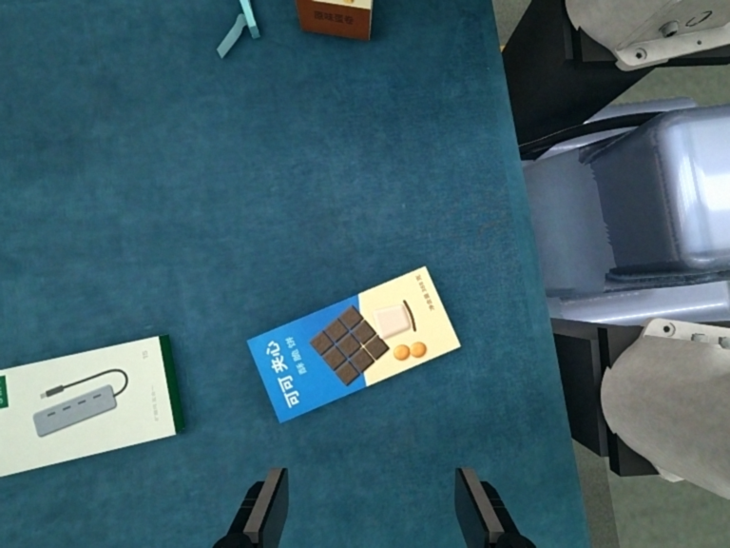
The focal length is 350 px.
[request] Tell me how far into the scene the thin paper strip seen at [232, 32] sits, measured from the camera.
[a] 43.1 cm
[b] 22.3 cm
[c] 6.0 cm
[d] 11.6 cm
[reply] a
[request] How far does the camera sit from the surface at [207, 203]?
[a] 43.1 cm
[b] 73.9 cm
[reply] a
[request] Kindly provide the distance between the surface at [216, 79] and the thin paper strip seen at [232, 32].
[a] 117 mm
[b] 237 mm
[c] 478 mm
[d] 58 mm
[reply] d
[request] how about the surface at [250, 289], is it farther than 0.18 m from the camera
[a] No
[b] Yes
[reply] b
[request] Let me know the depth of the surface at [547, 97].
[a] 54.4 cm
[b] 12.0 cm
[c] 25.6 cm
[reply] a
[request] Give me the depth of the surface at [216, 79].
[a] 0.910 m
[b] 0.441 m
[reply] b
